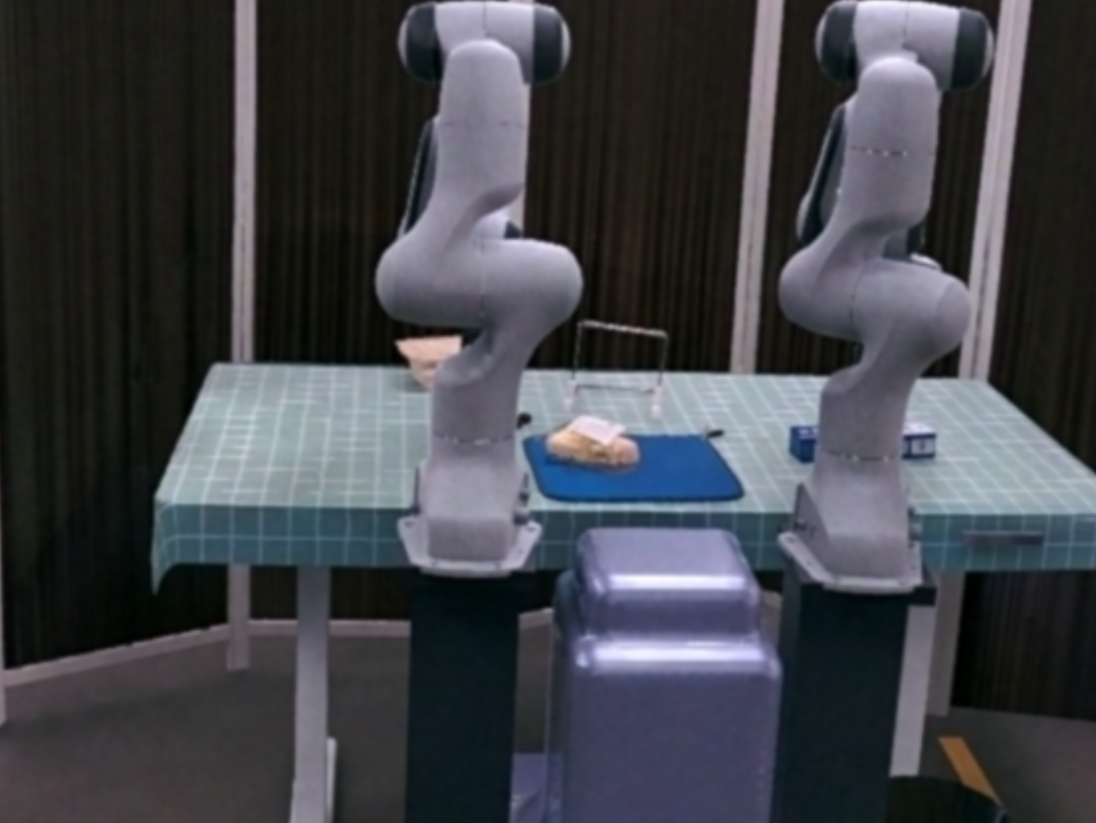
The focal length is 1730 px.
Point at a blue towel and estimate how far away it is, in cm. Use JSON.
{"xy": [696, 459], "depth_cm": 263.8}
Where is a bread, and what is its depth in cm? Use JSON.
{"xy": [613, 439], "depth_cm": 257.3}
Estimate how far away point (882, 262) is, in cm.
216.7
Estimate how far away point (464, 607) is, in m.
2.222
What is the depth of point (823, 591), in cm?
214.8
